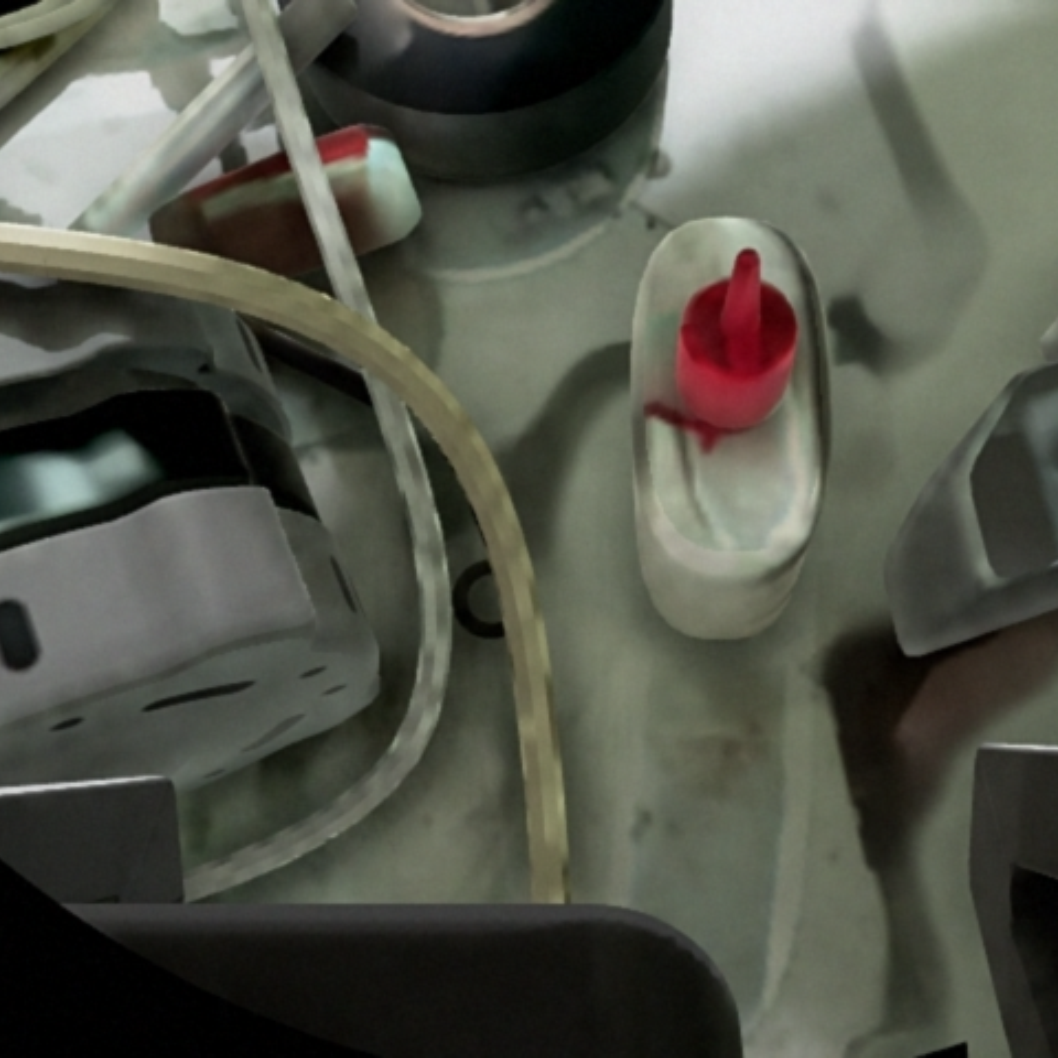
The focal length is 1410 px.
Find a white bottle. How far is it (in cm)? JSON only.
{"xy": [737, 569], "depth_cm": 20.3}
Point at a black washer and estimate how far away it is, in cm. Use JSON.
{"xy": [490, 629], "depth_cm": 25.0}
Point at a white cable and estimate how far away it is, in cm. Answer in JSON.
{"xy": [309, 829], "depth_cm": 23.3}
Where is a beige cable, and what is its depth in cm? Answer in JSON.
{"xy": [45, 243], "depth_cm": 17.3}
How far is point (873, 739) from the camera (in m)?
0.247
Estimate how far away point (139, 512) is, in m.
0.174
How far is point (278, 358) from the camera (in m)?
0.264
